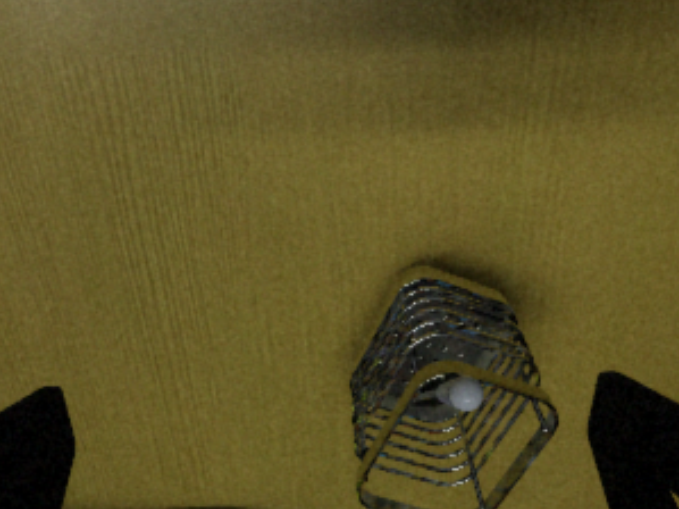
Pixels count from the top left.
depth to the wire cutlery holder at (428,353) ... 415 mm
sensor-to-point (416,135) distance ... 353 mm
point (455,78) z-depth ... 337 mm
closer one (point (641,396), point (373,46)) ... point (641,396)
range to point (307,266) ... 394 mm
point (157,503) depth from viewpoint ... 497 mm
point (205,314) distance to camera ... 410 mm
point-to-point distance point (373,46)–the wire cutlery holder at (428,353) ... 192 mm
